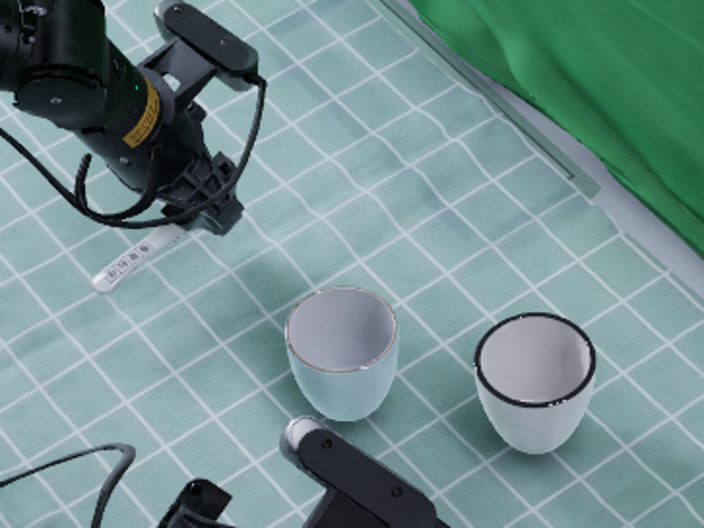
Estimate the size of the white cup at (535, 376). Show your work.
Physical size ≈ 9.0 cm
Endpoints: (535, 312), (535, 454)
Size in pixels = 454 - 312 = 142 px
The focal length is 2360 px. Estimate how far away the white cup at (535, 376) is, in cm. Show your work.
Depth = focal length · physical size / size in pixels = 2360 · 9.0 / 142 = 149.6 cm
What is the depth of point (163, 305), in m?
1.616
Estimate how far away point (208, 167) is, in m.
1.524
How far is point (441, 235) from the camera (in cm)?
164.4
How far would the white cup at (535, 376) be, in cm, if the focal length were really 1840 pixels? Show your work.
Depth = focal length · physical size / size in pixels = 1840 · 9.0 / 142 = 116.6 cm
